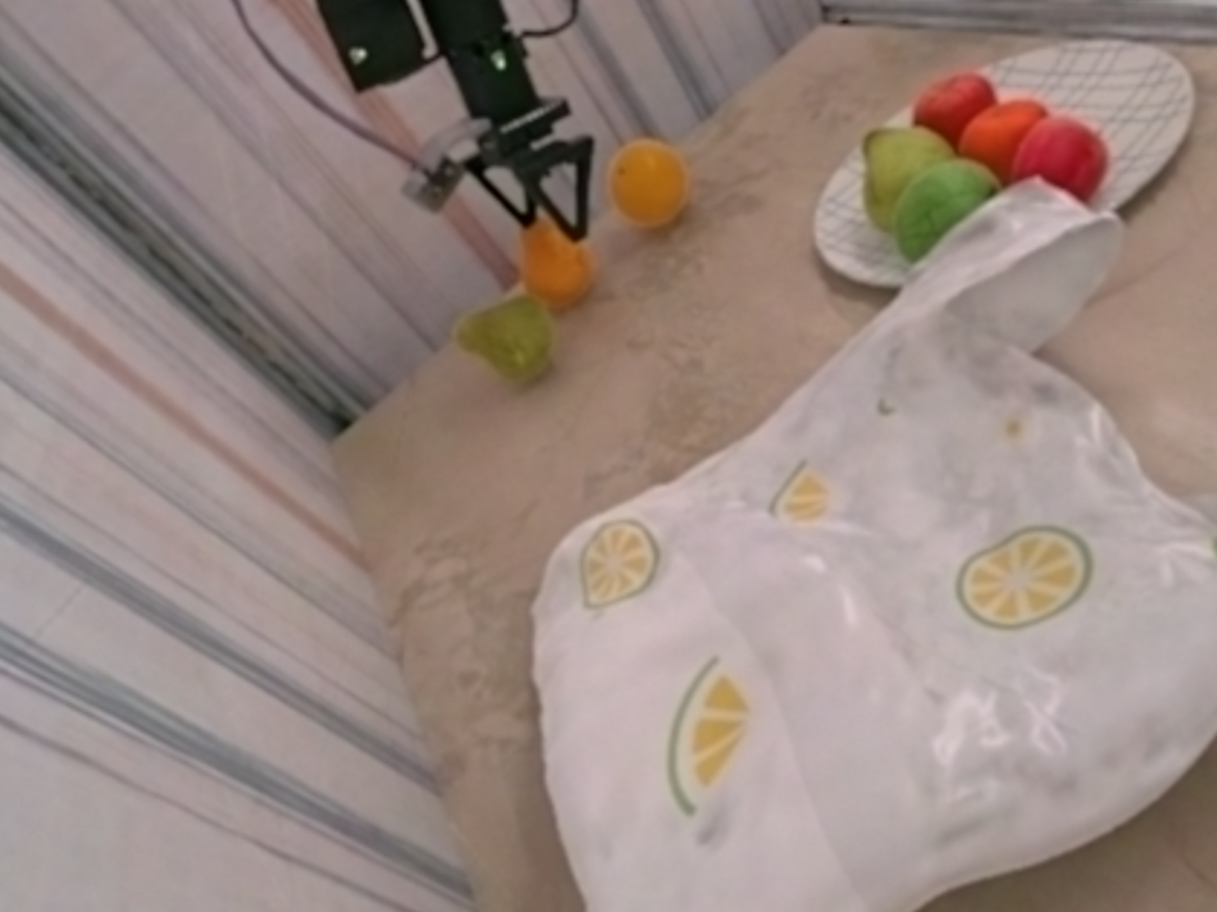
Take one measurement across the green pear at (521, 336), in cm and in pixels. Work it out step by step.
Real size ≈ 7.3 cm
Edge pixels: (473, 355), (551, 325)
Size in pixels = √((551 - 473)² + (355 - 325)²) = 84 px
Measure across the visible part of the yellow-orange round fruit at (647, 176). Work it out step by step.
Real size ≈ 7.6 cm
Edge pixels: (647, 139), (647, 225)
Size in pixels = 225 - 139 = 86 px
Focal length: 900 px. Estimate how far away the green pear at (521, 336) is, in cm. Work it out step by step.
Depth = focal length · real size / size in pixels = 900 · 7.3 / 84 = 78.2 cm
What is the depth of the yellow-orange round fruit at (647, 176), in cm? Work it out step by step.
Depth = focal length · real size / size in pixels = 900 · 7.6 / 86 = 79.5 cm
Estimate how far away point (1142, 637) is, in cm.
32.2
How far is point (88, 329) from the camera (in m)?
0.635
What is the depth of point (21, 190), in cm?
73.0
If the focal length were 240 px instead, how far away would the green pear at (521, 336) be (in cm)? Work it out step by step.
Depth = focal length · real size / size in pixels = 240 · 7.3 / 84 = 20.9 cm
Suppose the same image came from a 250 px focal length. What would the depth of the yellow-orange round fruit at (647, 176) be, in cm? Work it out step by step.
Depth = focal length · real size / size in pixels = 250 · 7.6 / 86 = 22.1 cm
